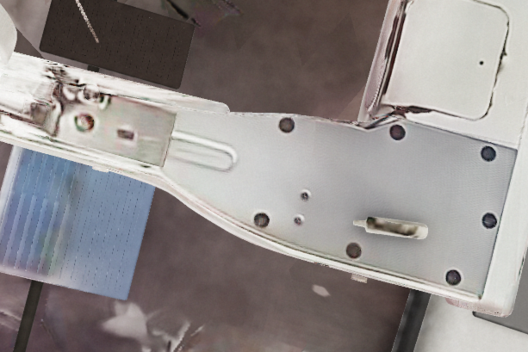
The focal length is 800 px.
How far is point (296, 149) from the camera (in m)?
0.42
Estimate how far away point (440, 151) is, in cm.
42.0
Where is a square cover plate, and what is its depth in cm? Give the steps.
Pixel: (482, 33)
Edge pixels: (399, 45), (497, 68)
Size in the image = √((497 − 399)² + (68 − 45)²) = 101 px
Physical size ≈ 5.3 cm
Depth = focal length × physical size / size in the image = 800 × 5.3 / 101 = 42.0 cm
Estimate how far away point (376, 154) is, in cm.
41.9
